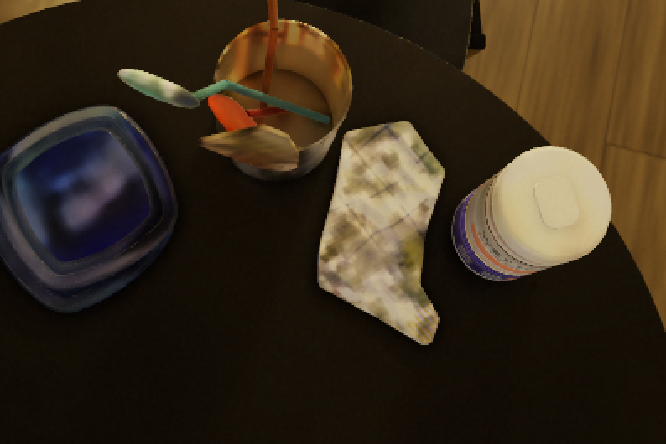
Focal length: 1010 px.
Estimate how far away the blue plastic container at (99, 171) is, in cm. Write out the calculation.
Physical span ≈ 17.7 cm
Edges: (5, 236), (160, 158)
Span in pixels = √((160 − 5)² + (236 − 158)²) = 174 px
Depth = focal length × physical span / span in pixels = 1010 × 17.7 / 174 = 102.7 cm
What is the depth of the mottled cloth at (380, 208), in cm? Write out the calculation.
Physical span ≈ 20.7 cm
Edges: (377, 316), (383, 124)
Span in pixels = √((383 − 377)² + (316 − 124)²) = 192 px
Depth = focal length × physical span / span in pixels = 1010 × 20.7 / 192 = 108.9 cm
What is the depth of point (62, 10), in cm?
114.8
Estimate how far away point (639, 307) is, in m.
1.117
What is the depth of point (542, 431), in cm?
107.2
